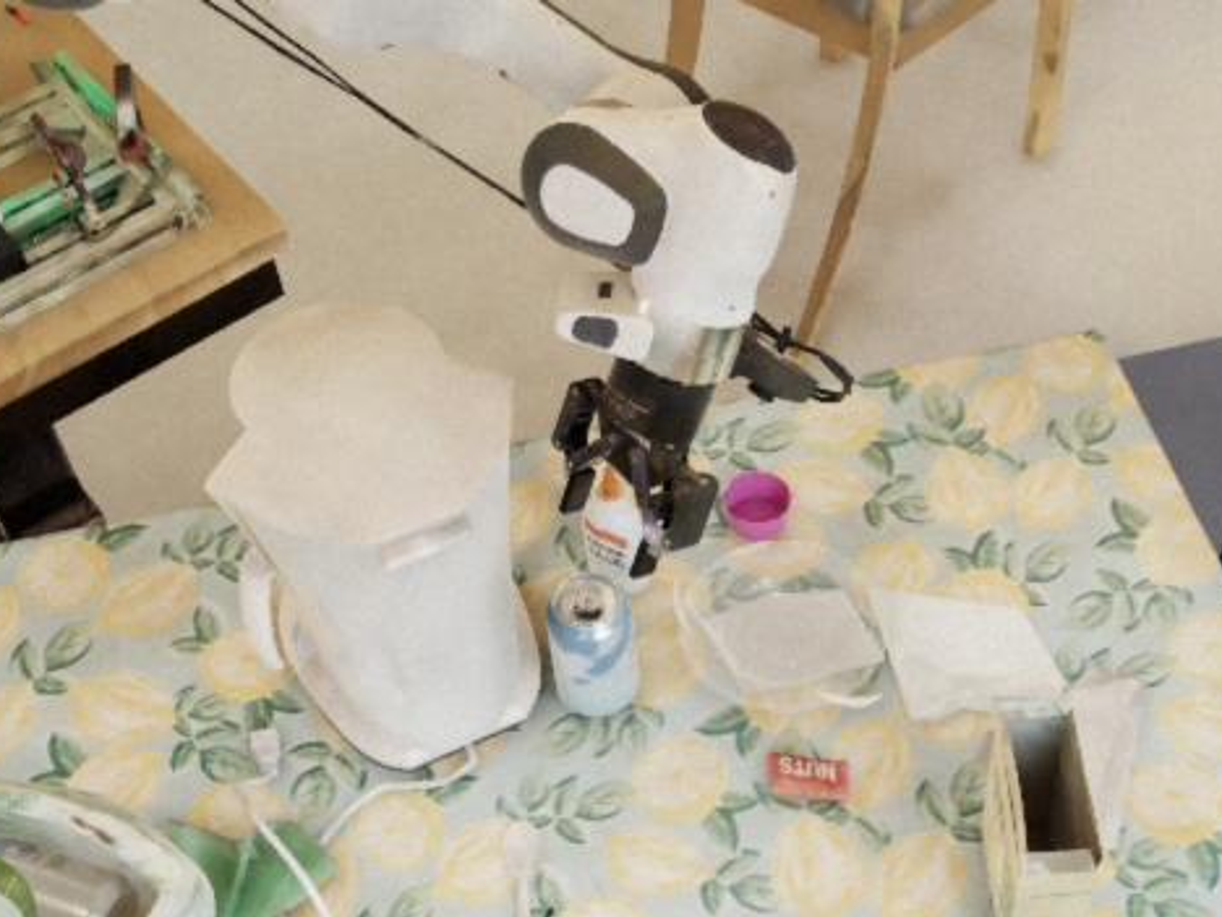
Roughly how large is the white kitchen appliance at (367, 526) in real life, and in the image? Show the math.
Actual size: about 36.8 cm
Opposite edges: (349, 300), (387, 768)
Size in pixels = sqrt((387 - 349)^2 + (768 - 300)^2) = 470 px
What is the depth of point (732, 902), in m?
1.485
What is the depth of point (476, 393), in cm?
139.4
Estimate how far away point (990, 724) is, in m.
1.575
